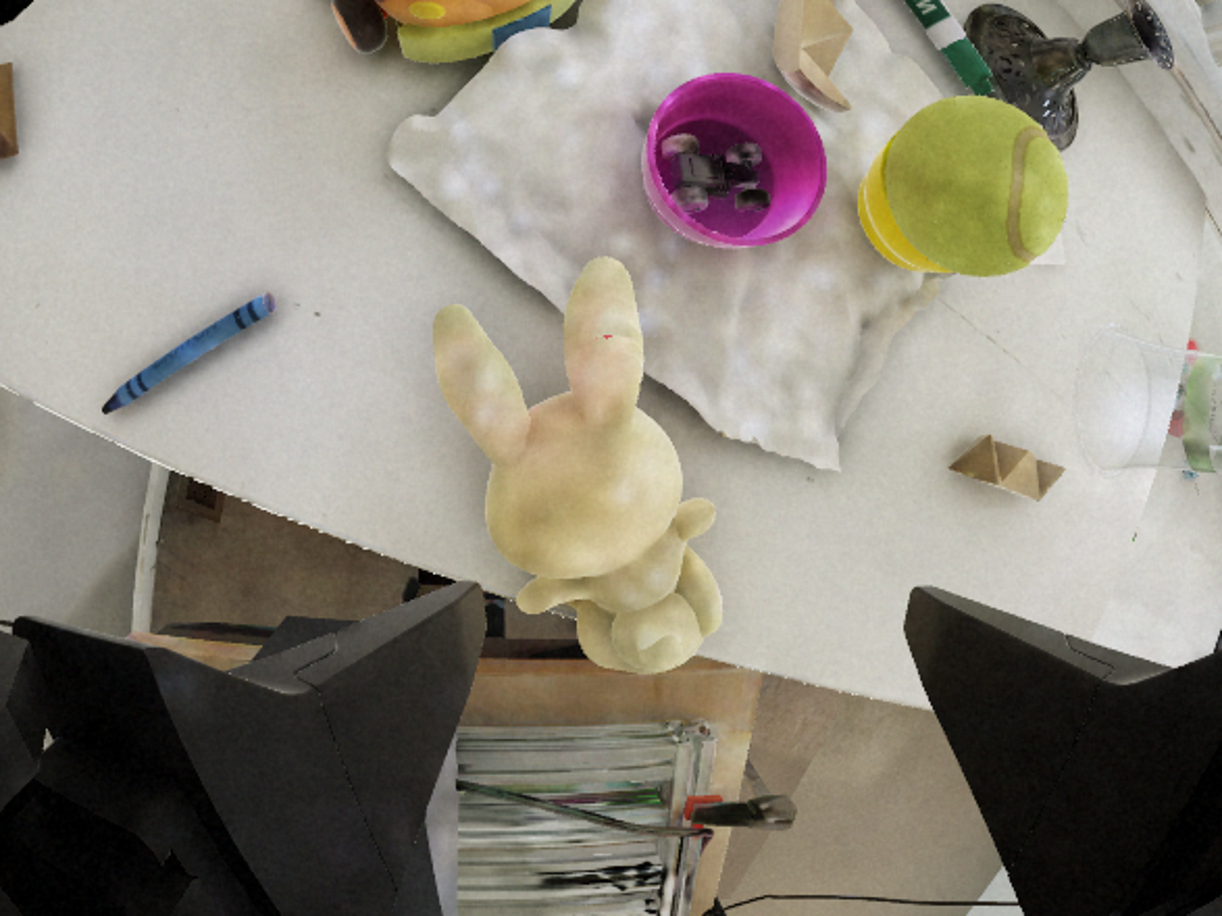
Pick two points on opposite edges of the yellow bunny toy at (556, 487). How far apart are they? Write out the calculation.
Actual span ≈ 5.8 cm
Edges: (485, 511), (674, 448)
Span in pixels = √((674 - 485)² + (511 - 448)²) = 199 px
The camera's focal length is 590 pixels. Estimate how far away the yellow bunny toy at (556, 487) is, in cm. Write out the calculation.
Distance = focal length · actual span / span in pixels = 590 · 5.8 / 199 = 17.2 cm
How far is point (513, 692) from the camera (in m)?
0.453
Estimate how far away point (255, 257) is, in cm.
15.2
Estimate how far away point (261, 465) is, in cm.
16.9
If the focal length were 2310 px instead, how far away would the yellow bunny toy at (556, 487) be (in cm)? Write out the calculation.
Distance = focal length · actual span / span in pixels = 2310 · 5.8 / 199 = 67.3 cm
